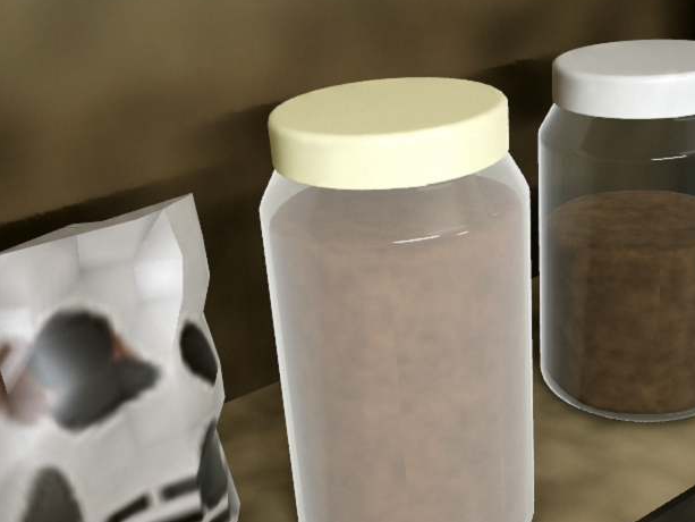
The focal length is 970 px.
- Depth comparison between the point at <552, 493> and the yellow lidded jar at <347, 212>: which is farther?
- the point at <552, 493>
- Which object lies further away from the lens, the white lidded jar at <647, 287> or the point at <163, 465>?
- the white lidded jar at <647, 287>
- How far does the yellow lidded jar at <347, 212> sit from the white lidded jar at <647, 287>?
- 13.7 cm
- Which is the closer of the two, the point at <66, 471> or the point at <35, 202>?
- the point at <66, 471>
